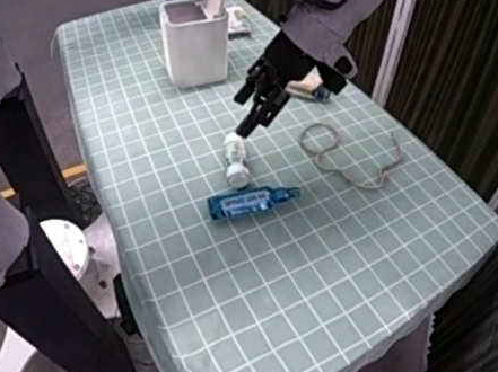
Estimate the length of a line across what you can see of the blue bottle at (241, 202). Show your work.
True span ≈ 13.3 cm
Opposite edges: (209, 209), (288, 194)
Span in pixels = √((288 − 209)² + (209 − 194)²) = 80 px
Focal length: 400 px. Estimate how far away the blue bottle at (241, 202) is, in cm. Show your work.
Depth = focal length × true span ÷ span in pixels = 400 × 13.3 ÷ 80 = 66.5 cm
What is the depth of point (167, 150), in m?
0.747
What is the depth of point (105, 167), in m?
0.698
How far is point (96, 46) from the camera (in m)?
1.002
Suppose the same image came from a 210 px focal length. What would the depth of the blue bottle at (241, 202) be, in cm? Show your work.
Depth = focal length × true span ÷ span in pixels = 210 × 13.3 ÷ 80 = 34.9 cm
